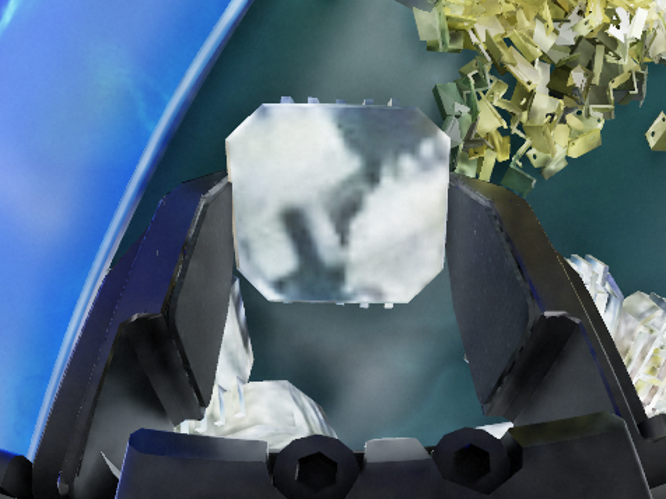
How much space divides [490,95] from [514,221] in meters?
0.060

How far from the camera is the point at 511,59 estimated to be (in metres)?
0.110

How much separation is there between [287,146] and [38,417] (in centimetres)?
10.3

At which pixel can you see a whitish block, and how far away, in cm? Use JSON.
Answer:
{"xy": [357, 200], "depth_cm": 9.4}

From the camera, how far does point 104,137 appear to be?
0.298 ft

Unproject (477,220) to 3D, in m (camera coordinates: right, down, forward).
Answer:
(0.025, -0.005, 0.078)

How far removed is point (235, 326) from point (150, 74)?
2.64 inches

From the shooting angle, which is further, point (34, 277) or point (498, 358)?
point (34, 277)

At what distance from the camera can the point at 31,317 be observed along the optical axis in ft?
0.328

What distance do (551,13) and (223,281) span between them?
11.7 centimetres

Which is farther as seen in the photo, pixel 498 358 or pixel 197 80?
pixel 197 80

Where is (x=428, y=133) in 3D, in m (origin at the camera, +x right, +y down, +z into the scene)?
(0.020, -0.024, 0.091)

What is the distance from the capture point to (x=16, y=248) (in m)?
0.096

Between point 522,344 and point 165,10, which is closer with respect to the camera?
point 522,344

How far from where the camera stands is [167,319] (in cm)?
5.6

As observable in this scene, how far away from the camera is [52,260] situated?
97mm

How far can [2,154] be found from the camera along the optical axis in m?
0.090

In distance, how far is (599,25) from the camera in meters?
0.112
